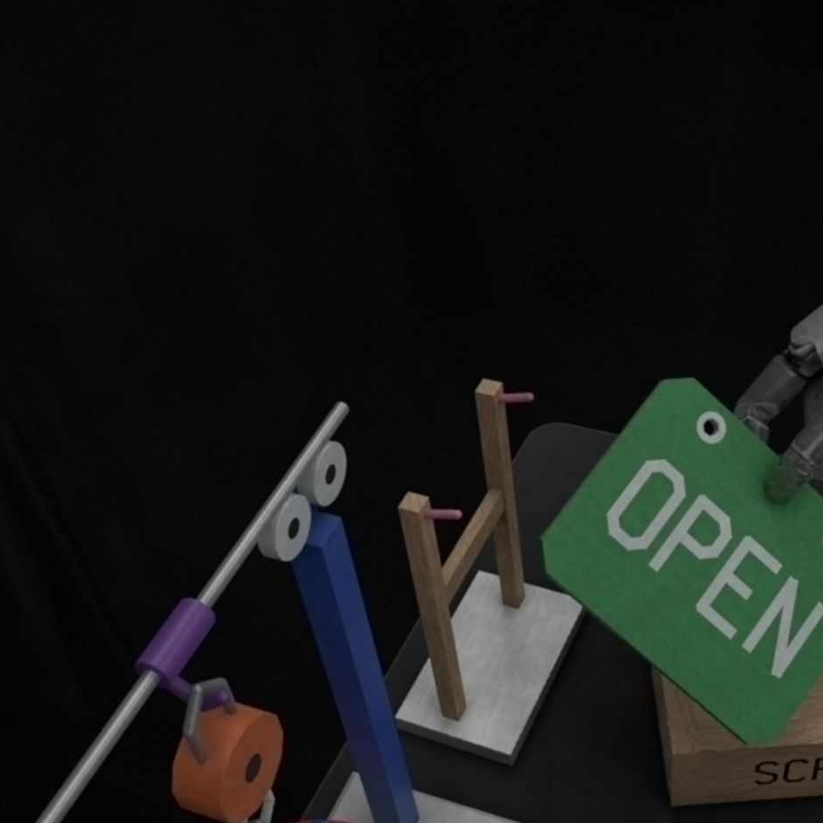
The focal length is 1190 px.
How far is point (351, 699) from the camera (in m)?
0.574
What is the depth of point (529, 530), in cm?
87.7
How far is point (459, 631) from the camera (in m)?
0.798
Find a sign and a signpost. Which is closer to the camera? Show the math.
Sign: at (671, 499), depth ≈ 62.3 cm
Signpost: at (515, 664), depth ≈ 77.6 cm
Compare the depths: 62.3 < 77.6
Closer: sign
